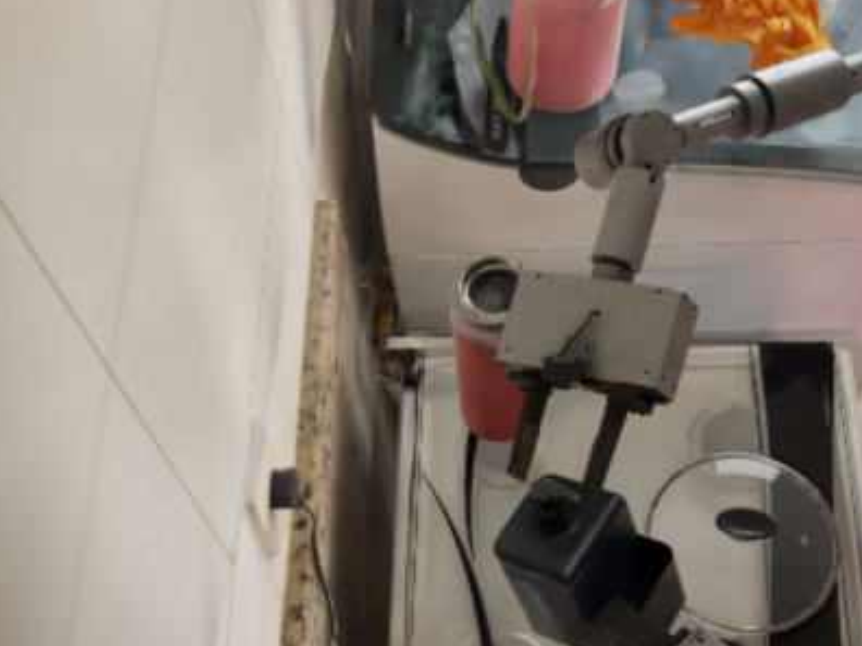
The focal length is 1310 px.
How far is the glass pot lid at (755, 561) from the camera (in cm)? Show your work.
Actual size ≈ 20.2 cm
Endpoints: (706, 456), (787, 628)
Size in the image = √((787 - 706)² + (628 - 456)²) = 190 px
Depth = focal length × actual size / size in the image = 1310 × 20.2 / 190 = 139.3 cm
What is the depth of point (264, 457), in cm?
111.6
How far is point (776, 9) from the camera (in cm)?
150.3
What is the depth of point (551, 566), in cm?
105.8
